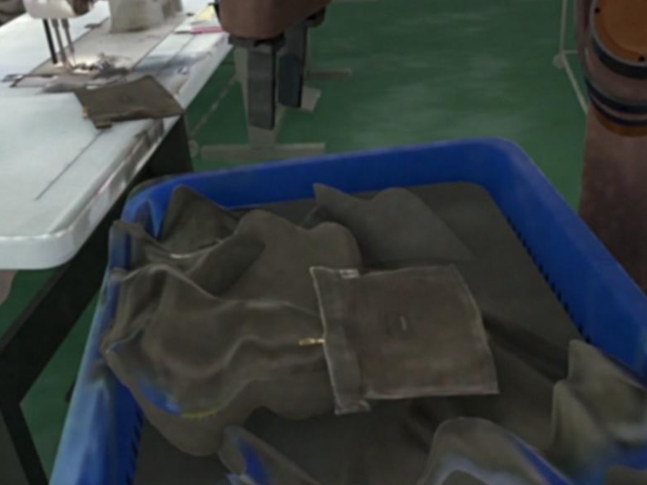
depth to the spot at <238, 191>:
1.047m
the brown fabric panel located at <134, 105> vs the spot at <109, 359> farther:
the brown fabric panel located at <134, 105>
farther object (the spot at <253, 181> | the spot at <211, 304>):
the spot at <253, 181>
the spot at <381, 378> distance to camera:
0.620m
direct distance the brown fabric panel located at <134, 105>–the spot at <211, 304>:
0.558m
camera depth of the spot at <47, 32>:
1.357m
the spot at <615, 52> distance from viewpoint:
0.436m
